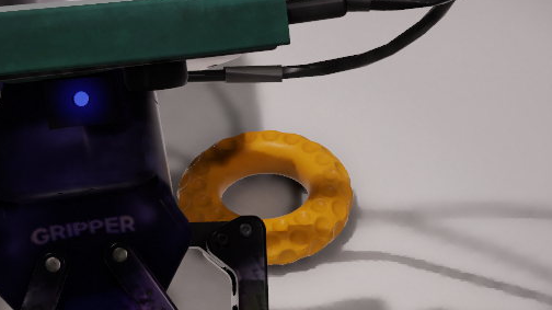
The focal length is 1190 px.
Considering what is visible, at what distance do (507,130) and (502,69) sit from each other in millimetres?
53

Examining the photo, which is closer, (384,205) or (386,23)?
(384,205)

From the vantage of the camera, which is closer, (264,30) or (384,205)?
(264,30)

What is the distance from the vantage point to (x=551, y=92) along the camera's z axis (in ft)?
2.204

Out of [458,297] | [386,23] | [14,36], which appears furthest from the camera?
[386,23]

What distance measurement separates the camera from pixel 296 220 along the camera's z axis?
0.574 metres

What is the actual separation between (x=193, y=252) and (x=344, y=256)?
0.245 ft

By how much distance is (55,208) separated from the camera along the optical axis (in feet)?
1.509

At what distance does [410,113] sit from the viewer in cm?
66.2

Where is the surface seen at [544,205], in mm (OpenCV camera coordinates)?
(136, 26, 608)

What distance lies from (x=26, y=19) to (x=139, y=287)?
0.404 ft

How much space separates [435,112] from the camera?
2.173 ft

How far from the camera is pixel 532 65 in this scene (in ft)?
2.263

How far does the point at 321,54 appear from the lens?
0.703 metres

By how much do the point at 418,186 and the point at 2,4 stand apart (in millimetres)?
261

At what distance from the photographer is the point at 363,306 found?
56.3 centimetres

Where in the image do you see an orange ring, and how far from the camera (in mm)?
[301,168], 607 mm

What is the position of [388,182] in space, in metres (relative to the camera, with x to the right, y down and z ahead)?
(0.059, 0.014, 0.623)
